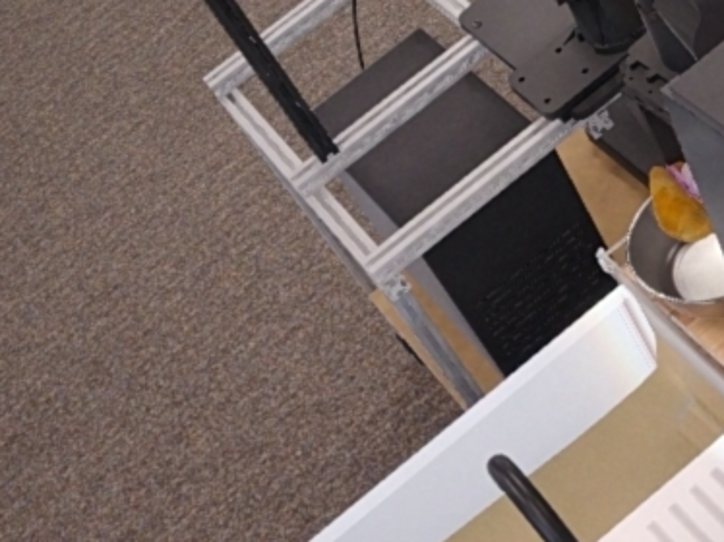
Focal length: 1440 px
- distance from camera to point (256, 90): 7.5 ft.
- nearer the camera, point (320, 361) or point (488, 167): Point (488, 167).
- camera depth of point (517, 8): 4.1 ft.
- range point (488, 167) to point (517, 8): 0.6 ft.
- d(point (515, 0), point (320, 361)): 2.4 ft.
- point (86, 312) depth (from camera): 7.0 ft.
